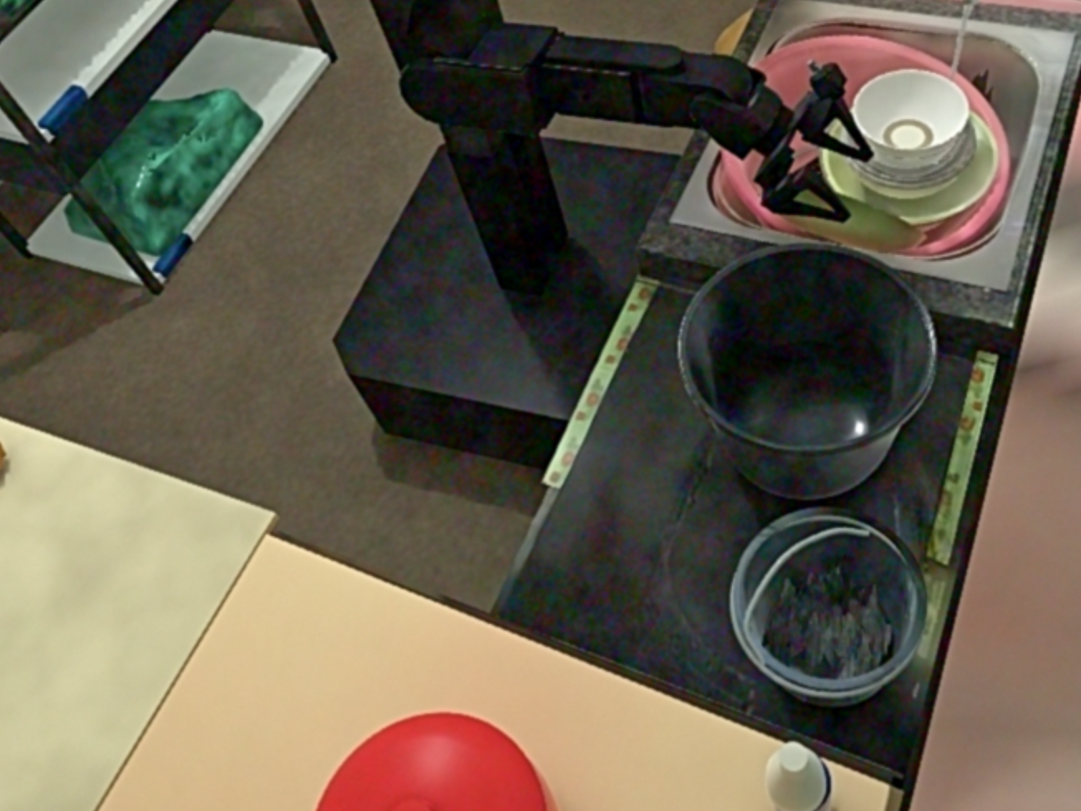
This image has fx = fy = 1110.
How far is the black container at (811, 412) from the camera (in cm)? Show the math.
Real size: about 23.4 cm
Edge pixels: (747, 255), (879, 463)
Apparent size = sqrt((879 - 747)^2 + (463 - 255)^2) = 246 px
Depth = focal length * real size / apparent size = 1110 * 23.4 / 246 = 105.6 cm
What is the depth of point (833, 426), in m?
1.142
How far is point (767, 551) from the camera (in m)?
0.976
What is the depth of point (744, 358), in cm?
115.8
